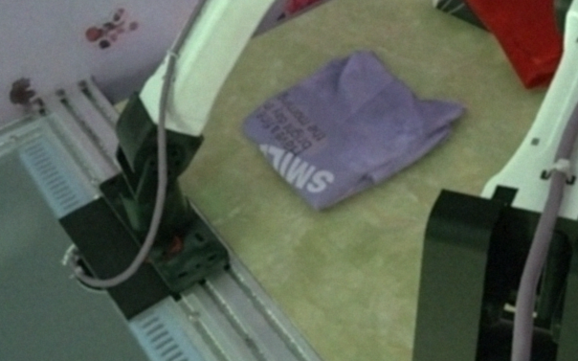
which of point (459, 332) and point (281, 205) does the camera see from farther away
Use a full sentence.
Answer: From the camera's viewpoint, the farther of point (459, 332) and point (281, 205) is point (281, 205).
Is point (307, 16) more remote from the camera than point (538, 84)?
Answer: Yes
Need depth of point (400, 248) from the camera. Answer in inches. Roughly is fine. Use a full sentence.
Answer: Point (400, 248) has a depth from the camera of 41 in.
depth from camera for point (174, 291)
Answer in inches. Roughly is fine. Use a full sentence.
Answer: From the viewpoint of this photo, point (174, 291) is 42 in away.
Find the depth of point (96, 113). Answer in inches. Roughly is fine. Use a full sentence.
Answer: Along the camera's viewing axis, point (96, 113) is 52 in out.
Point (174, 291) to point (307, 16), how far (inches)? Roughly is fine. Use a full sentence.
Answer: As the crow flies, point (174, 291) to point (307, 16) is 19 in.
Report the point-to-point distance between point (96, 113) and point (538, 84). Answer in inches. Roughly is fine. Use a full sentence.
Answer: The estimated distance from point (538, 84) to point (96, 113) is 22 in.
